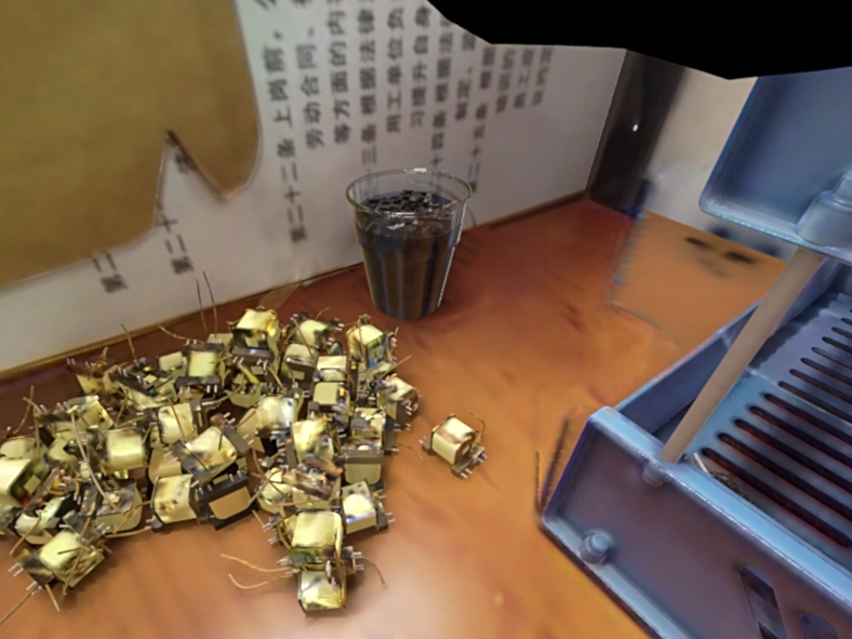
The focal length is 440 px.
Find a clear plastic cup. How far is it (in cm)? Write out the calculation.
Location: (394, 263)
Endpoints: (402, 168), (437, 306)
Span in the image = sqrt((437 - 402)^2 + (306 - 168)^2) = 142 px
Physical span ≈ 7.8 cm
Distance from the camera = focal length * physical span / span in the image = 440 * 7.8 / 142 = 24.2 cm
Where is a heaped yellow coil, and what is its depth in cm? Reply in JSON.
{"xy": [317, 587], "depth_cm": 13.3}
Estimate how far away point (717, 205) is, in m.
0.079
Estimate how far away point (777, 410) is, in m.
0.195
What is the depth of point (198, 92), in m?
0.186
